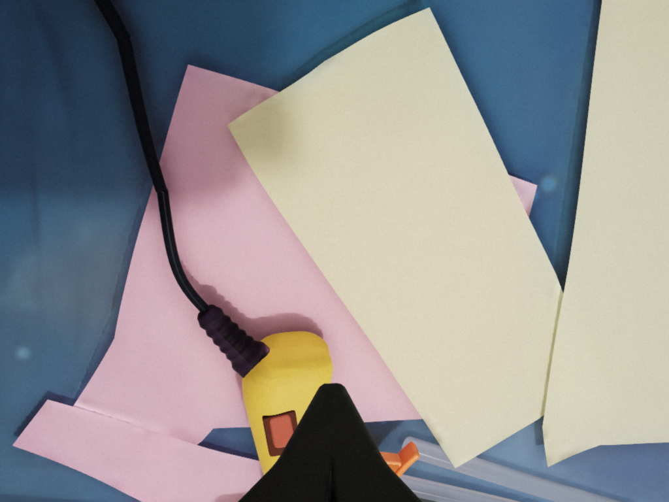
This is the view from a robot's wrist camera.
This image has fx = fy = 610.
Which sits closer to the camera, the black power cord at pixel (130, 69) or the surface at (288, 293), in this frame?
the black power cord at pixel (130, 69)
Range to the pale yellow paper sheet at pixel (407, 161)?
about 17.2 centimeters
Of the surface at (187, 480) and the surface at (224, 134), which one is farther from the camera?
the surface at (187, 480)
